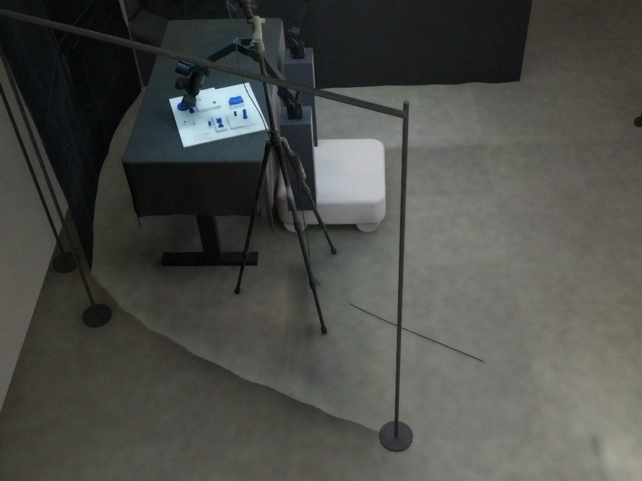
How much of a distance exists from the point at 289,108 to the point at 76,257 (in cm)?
114.9

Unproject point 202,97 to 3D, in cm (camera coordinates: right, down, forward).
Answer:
(-55.0, -66.7, 385.1)

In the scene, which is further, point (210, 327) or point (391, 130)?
point (391, 130)

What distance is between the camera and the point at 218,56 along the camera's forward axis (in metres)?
3.551

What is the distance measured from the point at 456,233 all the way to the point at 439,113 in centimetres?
104.1

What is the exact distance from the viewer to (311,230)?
4.282m

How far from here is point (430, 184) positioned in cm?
449.8

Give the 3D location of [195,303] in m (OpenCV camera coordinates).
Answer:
(-0.599, 0.302, 3.961)

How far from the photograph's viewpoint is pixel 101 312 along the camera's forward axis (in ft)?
12.906

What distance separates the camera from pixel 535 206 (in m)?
4.335

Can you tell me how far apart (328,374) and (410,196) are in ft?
4.071

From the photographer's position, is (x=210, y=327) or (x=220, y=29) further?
(x=220, y=29)

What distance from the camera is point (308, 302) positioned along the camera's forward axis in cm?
393.1

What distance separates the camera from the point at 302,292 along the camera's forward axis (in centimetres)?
397.8

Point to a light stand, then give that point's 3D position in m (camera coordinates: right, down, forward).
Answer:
(291, 158), at (-0.125, -0.344, 3.476)

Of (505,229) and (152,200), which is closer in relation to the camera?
(152,200)

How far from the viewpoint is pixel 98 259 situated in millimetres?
4205

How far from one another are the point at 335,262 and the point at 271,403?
2.857ft
